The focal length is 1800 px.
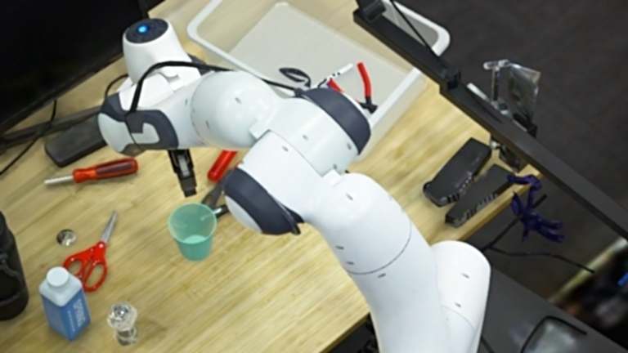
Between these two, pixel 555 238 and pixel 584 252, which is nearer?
pixel 555 238

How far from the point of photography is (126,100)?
8.668ft

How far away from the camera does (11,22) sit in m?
2.98

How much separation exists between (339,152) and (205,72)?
16.65 inches

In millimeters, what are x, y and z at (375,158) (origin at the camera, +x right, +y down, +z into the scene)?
(107, -32, 3126)

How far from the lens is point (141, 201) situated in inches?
121.46

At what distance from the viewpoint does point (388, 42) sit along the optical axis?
109.63 inches

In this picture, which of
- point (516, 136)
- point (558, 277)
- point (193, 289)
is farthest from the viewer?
point (558, 277)

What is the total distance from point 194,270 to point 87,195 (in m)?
0.24

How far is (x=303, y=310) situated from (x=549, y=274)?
3.447 ft

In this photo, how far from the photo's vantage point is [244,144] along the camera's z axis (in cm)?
237.2

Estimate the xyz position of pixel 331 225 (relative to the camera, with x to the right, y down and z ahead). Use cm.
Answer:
(2.3, 6.3, 230.4)

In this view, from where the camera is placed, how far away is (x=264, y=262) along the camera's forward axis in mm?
3012

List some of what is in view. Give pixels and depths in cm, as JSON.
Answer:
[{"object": "scissors", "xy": [100, 245], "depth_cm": 302.5}, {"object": "teal cup", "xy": [190, 232], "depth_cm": 303.2}, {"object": "red handled screwdriver", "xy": [104, 168], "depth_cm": 308.8}, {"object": "black whiteboard eraser", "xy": [63, 156], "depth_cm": 311.1}]

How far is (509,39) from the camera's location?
166.57 inches

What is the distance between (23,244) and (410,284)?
913 millimetres

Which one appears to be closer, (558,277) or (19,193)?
(19,193)

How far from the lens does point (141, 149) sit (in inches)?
102.35
